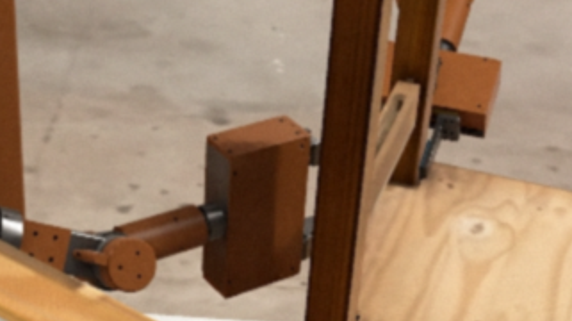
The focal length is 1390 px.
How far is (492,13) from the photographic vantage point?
10.198ft

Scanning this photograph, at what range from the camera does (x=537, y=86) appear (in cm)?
281.7

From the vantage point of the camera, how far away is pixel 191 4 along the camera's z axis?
3.045m

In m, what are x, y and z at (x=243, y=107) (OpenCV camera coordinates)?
(-0.081, -0.100, 2.661)

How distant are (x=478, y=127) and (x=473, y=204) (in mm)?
116

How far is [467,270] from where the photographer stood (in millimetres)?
1432

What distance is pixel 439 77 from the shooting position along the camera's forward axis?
5.376 feet

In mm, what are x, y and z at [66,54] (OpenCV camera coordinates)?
(-438, -211, 2804)

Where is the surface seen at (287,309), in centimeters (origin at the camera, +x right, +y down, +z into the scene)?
(0.3, 22.9, 213.0)

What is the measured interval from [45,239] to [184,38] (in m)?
1.779

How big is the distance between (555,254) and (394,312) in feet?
0.705

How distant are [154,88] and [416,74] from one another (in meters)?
1.270

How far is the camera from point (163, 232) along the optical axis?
1246mm

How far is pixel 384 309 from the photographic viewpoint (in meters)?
1.363

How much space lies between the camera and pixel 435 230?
1491 mm

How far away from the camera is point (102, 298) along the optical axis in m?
0.676
